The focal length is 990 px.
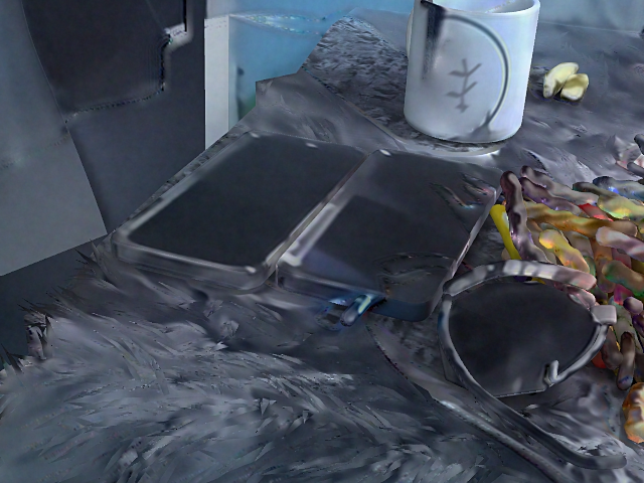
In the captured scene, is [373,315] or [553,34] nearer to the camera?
[373,315]

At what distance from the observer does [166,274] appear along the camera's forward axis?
0.474m

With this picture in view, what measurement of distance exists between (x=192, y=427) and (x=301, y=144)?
249 millimetres

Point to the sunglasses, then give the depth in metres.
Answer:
(500, 362), 0.403 metres

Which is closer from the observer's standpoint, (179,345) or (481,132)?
(179,345)

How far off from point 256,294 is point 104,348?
0.079 meters

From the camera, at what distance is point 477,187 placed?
54.7 cm

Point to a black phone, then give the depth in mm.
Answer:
(354, 262), 469 mm

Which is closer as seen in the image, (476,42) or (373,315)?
(373,315)

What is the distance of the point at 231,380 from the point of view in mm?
392

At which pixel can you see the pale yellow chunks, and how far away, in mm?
(554, 76), 712 mm

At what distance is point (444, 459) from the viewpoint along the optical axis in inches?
14.51

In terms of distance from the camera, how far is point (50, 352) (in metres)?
0.405

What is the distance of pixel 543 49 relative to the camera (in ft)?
2.662

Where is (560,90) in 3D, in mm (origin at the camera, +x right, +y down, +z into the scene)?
(175, -111, 729)

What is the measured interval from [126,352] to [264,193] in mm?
145

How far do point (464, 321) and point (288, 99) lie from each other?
1.007 feet

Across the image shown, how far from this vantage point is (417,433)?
0.378 m

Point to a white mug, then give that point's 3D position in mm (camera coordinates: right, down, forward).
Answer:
(451, 88), at (79, -94, 610)

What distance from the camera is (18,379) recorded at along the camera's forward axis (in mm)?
398

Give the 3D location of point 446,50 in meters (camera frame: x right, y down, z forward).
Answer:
(0.075, -0.115, 0.601)
